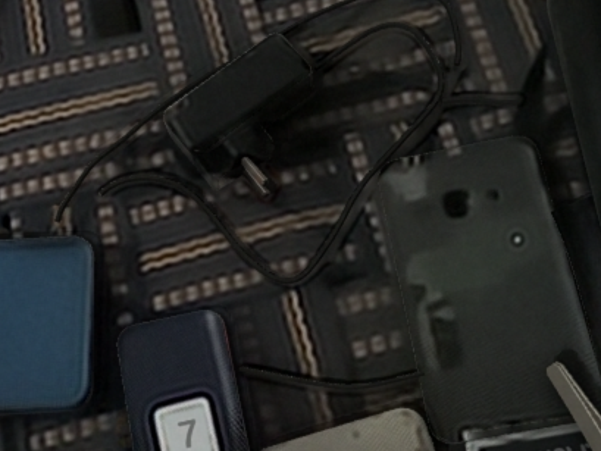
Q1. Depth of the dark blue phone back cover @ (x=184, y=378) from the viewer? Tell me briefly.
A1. I'd say 430 mm.

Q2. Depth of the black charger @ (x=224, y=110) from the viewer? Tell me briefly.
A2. I'd say 456 mm.

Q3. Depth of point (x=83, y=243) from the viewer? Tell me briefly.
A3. I'd say 452 mm.

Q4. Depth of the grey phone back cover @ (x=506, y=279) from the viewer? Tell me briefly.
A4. I'd say 435 mm.

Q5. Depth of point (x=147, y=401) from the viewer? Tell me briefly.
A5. I'd say 427 mm.

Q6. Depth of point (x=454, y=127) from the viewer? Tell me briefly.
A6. I'd say 466 mm.

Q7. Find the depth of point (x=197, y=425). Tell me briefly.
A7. Its depth is about 423 mm.

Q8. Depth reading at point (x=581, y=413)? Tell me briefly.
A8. Around 405 mm.

